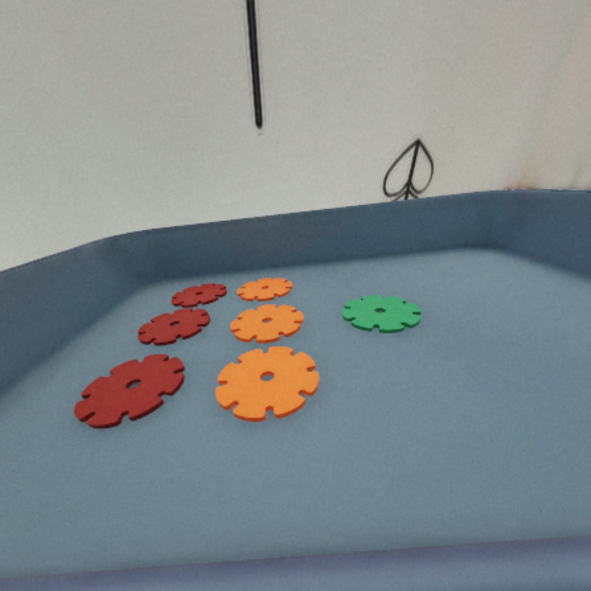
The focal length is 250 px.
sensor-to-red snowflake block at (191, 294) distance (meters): 0.153
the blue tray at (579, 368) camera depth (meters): 0.071
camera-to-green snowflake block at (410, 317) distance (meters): 0.103
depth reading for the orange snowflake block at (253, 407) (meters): 0.065
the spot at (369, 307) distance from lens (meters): 0.115
